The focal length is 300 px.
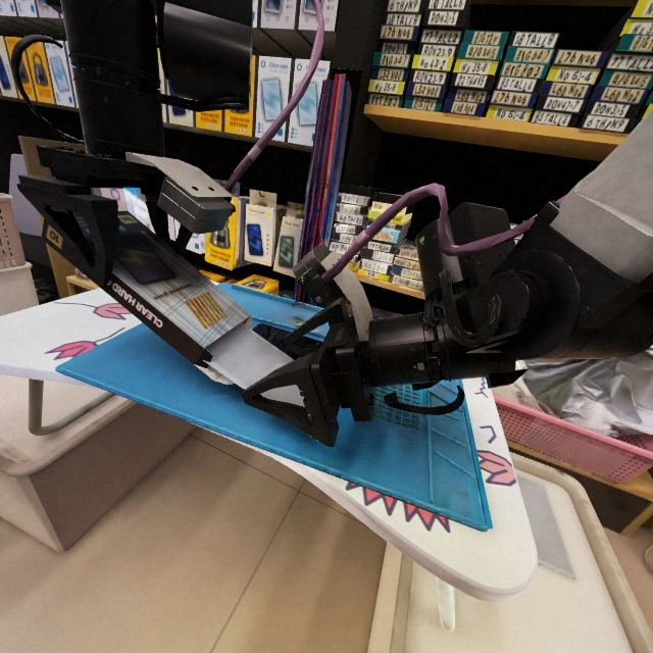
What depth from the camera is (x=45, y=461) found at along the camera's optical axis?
1.434 feet

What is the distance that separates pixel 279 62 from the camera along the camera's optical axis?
761 millimetres

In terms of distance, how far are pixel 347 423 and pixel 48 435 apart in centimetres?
53.1

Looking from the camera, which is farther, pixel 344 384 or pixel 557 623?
pixel 557 623

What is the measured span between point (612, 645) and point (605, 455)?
0.421m

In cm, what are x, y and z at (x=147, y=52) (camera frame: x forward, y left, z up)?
(21.9, 13.1, 20.1)

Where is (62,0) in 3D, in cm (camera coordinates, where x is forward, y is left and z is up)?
(19.6, 17.3, 21.4)

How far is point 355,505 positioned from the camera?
23.1 centimetres

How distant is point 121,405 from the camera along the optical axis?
550 millimetres

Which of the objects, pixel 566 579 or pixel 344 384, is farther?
pixel 566 579

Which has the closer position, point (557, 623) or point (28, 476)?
point (557, 623)

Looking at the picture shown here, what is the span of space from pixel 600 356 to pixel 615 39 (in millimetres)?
840

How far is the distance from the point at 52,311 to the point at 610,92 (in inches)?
41.60

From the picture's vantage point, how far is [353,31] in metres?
0.672

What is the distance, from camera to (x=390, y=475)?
25.4 centimetres

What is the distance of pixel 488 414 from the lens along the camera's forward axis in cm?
35.4

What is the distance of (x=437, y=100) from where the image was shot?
709mm

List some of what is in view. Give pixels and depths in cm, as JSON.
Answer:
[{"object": "white patterned table", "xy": [458, 546], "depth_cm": 21.4}]
